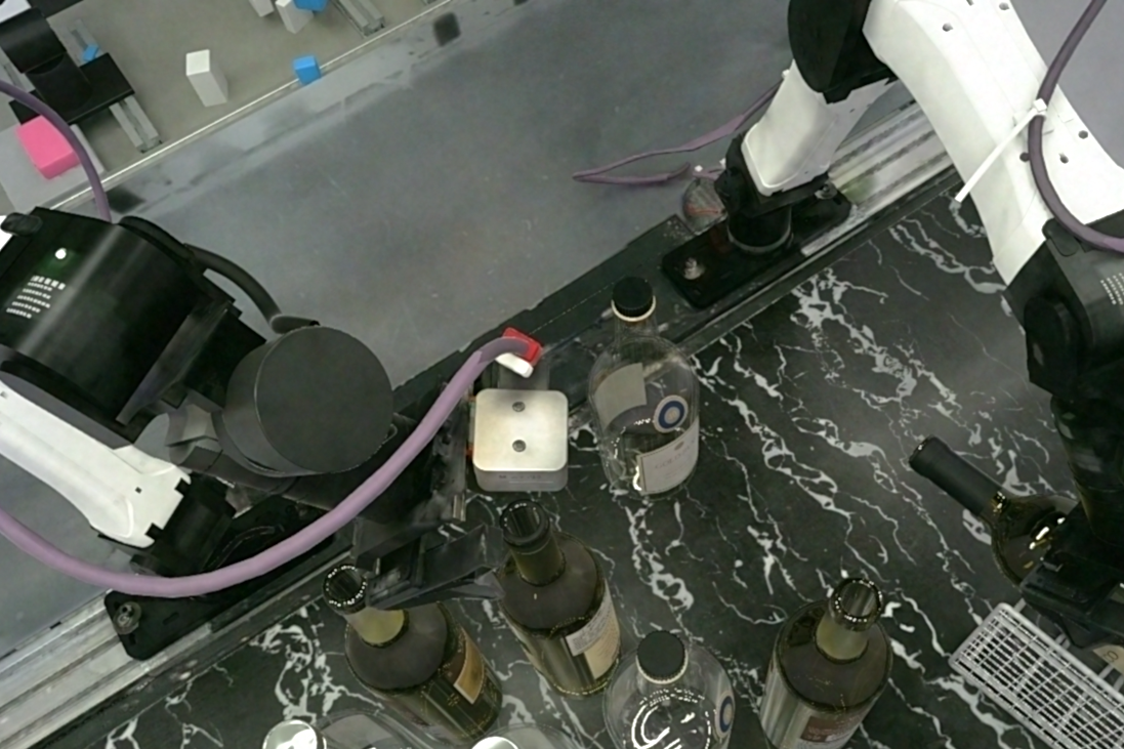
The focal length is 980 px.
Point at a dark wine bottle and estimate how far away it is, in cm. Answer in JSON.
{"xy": [577, 622], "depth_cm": 64.1}
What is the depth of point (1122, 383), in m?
0.496
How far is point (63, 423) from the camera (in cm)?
64.2
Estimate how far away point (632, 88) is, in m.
1.100
